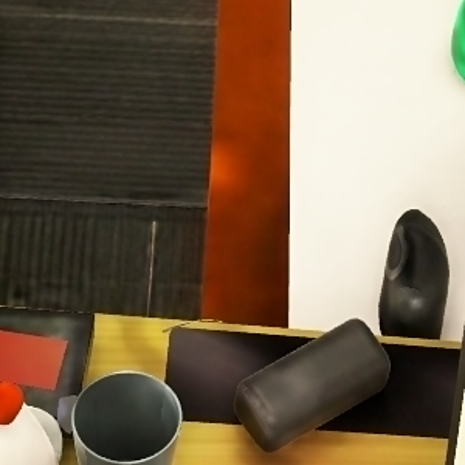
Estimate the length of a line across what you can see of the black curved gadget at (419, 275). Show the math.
Actual size ~ 6.1 cm
Edges: (384, 270), (449, 280)
Size in the image = sqrt((449 - 384)**2 + (280 - 270)**2) = 66 px
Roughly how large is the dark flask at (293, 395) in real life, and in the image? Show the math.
Actual size ~ 13.4 cm
Edges: (243, 425), (381, 345)
Size in the image = sqrt((381 - 243)**2 + (425 - 345)**2) = 160 px
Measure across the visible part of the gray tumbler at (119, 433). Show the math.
Actual size ~ 8.4 cm
Edges: (73, 433), (179, 433)
Size in the image = 179 - 73 = 106 px
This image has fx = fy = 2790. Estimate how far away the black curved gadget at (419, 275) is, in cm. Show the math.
Distance from the camera = focal length * actual size / size in the image = 2790 * 6.1 / 66 = 257.9 cm
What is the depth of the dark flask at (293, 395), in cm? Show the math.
Distance from the camera = focal length * actual size / size in the image = 2790 * 13.4 / 160 = 233.7 cm
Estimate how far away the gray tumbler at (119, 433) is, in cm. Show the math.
Distance from the camera = focal length * actual size / size in the image = 2790 * 8.4 / 106 = 221.1 cm
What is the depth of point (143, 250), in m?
3.394
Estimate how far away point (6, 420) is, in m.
2.126
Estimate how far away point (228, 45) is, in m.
3.580
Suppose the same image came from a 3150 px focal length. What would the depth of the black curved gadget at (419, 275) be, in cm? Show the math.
Distance from the camera = focal length * actual size / size in the image = 3150 * 6.1 / 66 = 291.1 cm
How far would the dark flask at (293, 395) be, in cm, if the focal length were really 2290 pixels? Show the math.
Distance from the camera = focal length * actual size / size in the image = 2290 * 13.4 / 160 = 191.8 cm
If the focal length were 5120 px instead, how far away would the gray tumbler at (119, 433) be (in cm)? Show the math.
Distance from the camera = focal length * actual size / size in the image = 5120 * 8.4 / 106 = 405.7 cm
